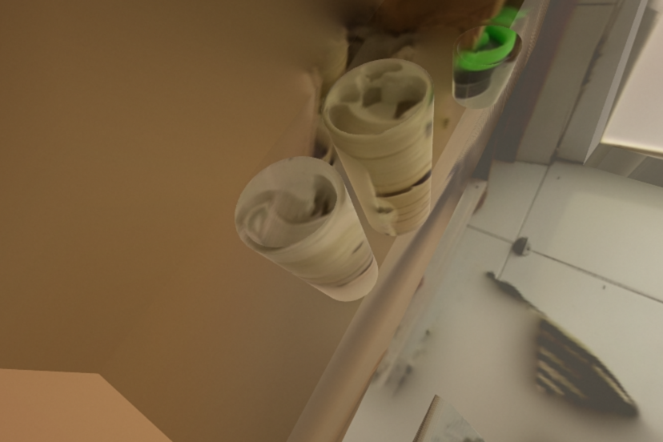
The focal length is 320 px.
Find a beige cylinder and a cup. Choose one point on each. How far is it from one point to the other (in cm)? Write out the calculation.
Beige cylinder: at (310, 210), depth ≈ 28.6 cm
Cup: at (475, 72), depth ≈ 45.4 cm
Difference across the image ≈ 29.1 cm
Depth difference = 45.4 - 28.6 = 16.8 cm
Distance = √(difference across the image² + depth difference²) = √(29.1² + 16.8²) = 33.6 cm
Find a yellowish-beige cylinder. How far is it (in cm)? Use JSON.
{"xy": [371, 142], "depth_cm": 27.1}
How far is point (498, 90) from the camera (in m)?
0.487
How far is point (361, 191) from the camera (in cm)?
35.6
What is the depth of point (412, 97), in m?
0.311
